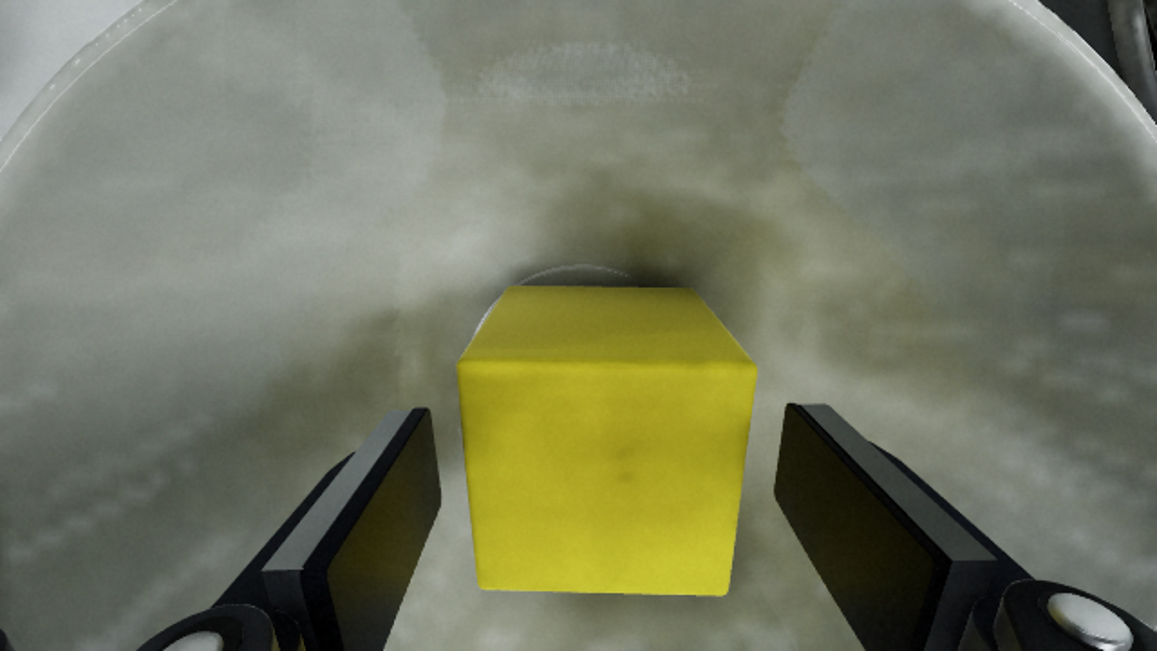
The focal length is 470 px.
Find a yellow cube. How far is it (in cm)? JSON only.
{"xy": [599, 438], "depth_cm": 7.9}
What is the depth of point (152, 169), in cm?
4.9
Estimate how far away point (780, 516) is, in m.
0.12
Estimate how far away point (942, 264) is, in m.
0.07
